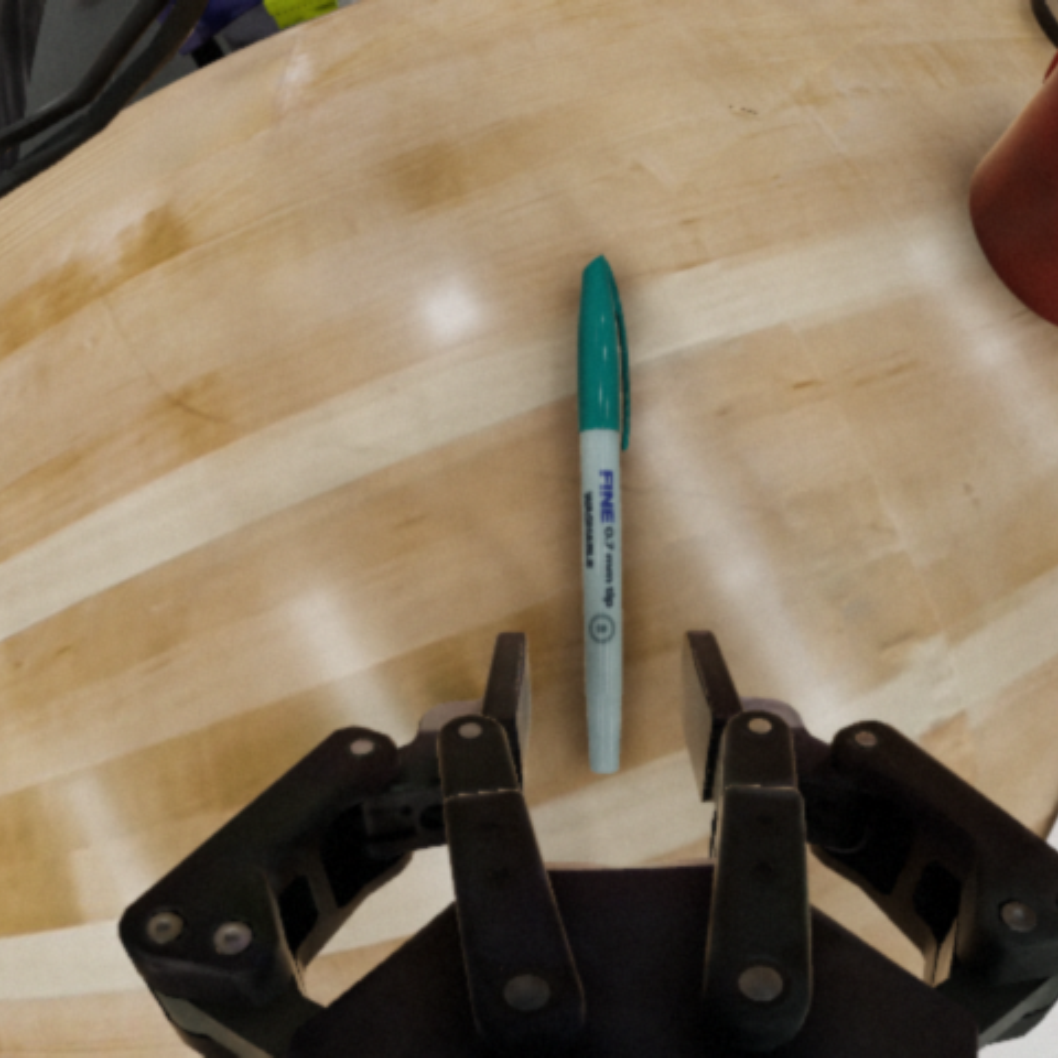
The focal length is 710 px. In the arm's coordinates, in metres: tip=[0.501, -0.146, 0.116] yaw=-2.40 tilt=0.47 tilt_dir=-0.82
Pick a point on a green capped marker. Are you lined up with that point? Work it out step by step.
Green capped marker: pixel (600, 576)
Spot straight below the gripper: (601, 660)
Gap right in the picture ≈ 0.000 m
Gap up in the picture ≈ 0.022 m
Picture right, in the arm's axes = (cos(yaw), sin(yaw)) = (cos(-2.40), sin(-2.40)) = (-0.737, -0.675)
Picture up, in the arm's axes = (-sin(yaw), cos(yaw)) = (0.675, -0.737)
Move = gap right × picture right + gap up × picture up = 0.000 × (-0.737, -0.675) + 0.022 × (0.675, -0.737) = (0.015, -0.016) m
Target = tip + move = (0.501, -0.146) + (0.015, -0.016) = (0.516, -0.162) m
Length of the move = √(0.015² + (-0.016)²) = 0.022 m
Lined up (within 0.02 m)? 0.022 ≥ 0.02, so no
